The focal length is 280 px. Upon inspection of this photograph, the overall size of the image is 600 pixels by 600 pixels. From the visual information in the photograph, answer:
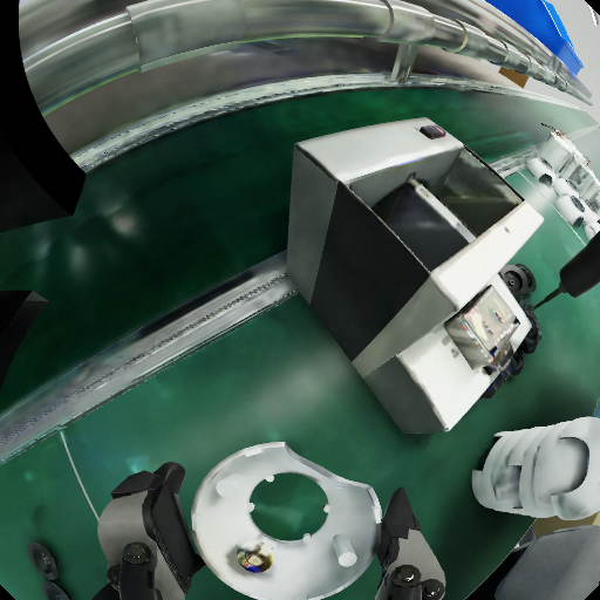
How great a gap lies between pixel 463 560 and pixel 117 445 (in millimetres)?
317

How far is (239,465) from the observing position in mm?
109

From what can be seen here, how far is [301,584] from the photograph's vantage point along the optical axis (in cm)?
8.1

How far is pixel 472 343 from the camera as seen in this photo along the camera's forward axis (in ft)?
0.479

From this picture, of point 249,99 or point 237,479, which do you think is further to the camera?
point 249,99

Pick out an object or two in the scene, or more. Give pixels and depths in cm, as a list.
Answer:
- black cylinder [574, 273]: 13.5 cm
- empty housing [295, 579]: 8.4 cm
- screw feeder machine [433, 204]: 14.6 cm

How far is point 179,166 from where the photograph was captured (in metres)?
0.331

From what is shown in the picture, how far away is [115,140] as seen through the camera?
359 millimetres

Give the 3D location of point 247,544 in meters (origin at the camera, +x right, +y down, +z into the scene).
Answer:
(-0.024, 0.114, 0.097)

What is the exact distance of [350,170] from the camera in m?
0.128

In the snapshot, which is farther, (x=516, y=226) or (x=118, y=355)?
(x=118, y=355)

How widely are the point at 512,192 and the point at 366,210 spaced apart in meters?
0.121

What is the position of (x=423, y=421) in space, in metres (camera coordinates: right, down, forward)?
(0.080, 0.078, 0.160)

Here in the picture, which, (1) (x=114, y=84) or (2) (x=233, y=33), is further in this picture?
(1) (x=114, y=84)

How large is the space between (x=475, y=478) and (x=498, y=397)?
8.2 centimetres

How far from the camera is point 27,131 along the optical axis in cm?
0.8

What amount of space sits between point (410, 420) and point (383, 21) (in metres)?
0.243

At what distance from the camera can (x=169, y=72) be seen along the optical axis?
1.849 feet
